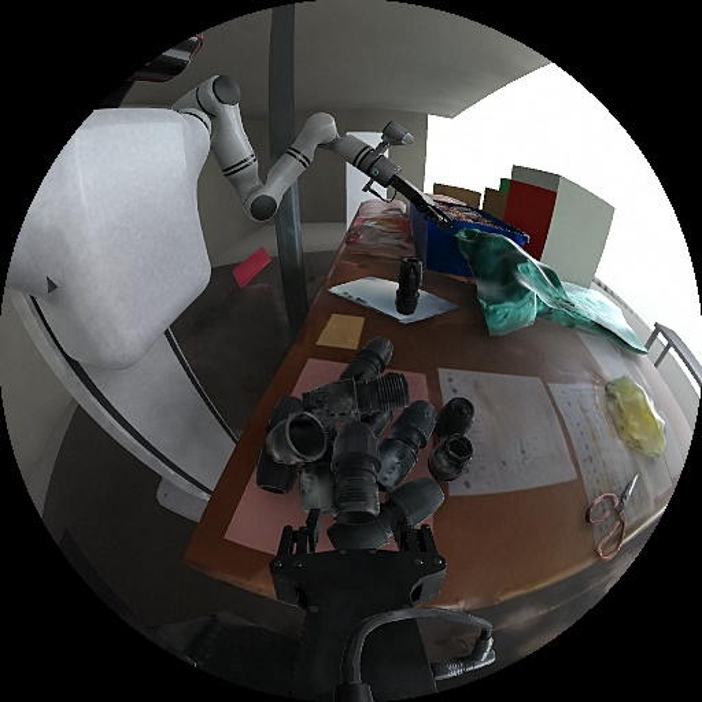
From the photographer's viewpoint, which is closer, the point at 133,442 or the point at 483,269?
the point at 133,442

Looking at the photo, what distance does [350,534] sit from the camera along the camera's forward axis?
0.541ft

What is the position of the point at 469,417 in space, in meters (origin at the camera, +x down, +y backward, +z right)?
(0.077, -0.250, 0.137)

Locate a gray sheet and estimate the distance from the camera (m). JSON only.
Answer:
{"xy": [359, 292], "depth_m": 0.540}

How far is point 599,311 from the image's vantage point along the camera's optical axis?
455 mm

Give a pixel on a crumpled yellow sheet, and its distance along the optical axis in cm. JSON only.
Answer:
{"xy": [617, 395], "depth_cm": 28.1}

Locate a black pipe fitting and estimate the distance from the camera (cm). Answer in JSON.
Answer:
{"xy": [347, 457], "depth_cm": 19.6}

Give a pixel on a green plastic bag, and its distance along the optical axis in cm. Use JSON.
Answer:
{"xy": [494, 262], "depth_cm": 46.7}

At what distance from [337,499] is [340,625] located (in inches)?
4.62

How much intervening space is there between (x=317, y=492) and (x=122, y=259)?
0.274 meters

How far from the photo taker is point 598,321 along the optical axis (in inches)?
16.03

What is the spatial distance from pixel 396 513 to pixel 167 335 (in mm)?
491

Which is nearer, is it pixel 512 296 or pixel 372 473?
pixel 372 473

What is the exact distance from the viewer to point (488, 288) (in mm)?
407

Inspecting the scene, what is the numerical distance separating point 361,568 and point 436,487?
13.9 centimetres

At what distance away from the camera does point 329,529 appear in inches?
6.91

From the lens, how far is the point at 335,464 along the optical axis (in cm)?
20.4

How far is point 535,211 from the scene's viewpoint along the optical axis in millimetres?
530

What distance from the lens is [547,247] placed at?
0.542 metres

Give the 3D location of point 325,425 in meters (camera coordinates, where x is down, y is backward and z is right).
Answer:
(0.081, -0.253, -0.027)

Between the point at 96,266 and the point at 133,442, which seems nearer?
the point at 96,266
